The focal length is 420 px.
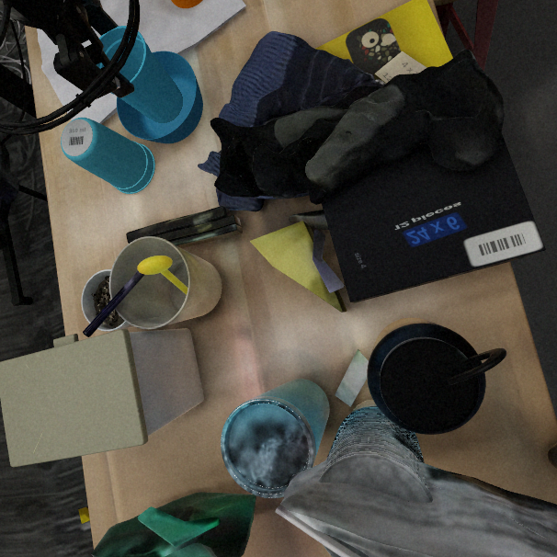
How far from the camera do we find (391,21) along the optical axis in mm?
511

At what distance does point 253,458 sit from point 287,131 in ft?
1.140

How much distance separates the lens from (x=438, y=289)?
48.7 cm

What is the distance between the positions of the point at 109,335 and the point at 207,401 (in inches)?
7.34

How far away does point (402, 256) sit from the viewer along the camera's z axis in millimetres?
446

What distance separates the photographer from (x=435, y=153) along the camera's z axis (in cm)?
42.8

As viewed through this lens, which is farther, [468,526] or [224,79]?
[224,79]

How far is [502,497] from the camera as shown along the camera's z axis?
27.3 centimetres

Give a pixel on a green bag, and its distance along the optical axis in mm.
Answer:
(198, 539), 390 mm

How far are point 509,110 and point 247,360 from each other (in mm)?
1369

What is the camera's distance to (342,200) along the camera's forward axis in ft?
1.526

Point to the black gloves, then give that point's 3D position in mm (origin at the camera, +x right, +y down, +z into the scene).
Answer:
(394,123), at (113, -151, 417)

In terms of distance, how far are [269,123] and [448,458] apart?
1.397 feet

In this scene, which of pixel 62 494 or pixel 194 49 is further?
pixel 62 494

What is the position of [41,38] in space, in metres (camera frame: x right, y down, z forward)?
(-0.379, -0.385, 0.645)

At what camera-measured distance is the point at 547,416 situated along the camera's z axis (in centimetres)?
45.3

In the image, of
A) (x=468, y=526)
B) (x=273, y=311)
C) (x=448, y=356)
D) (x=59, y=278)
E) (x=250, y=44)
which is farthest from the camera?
(x=59, y=278)

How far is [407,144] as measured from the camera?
0.416m

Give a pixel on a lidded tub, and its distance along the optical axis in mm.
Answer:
(112,388), 403 mm

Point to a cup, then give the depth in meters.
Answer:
(142,288), 0.509 meters

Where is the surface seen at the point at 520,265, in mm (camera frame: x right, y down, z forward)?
(773, -44, 1400)
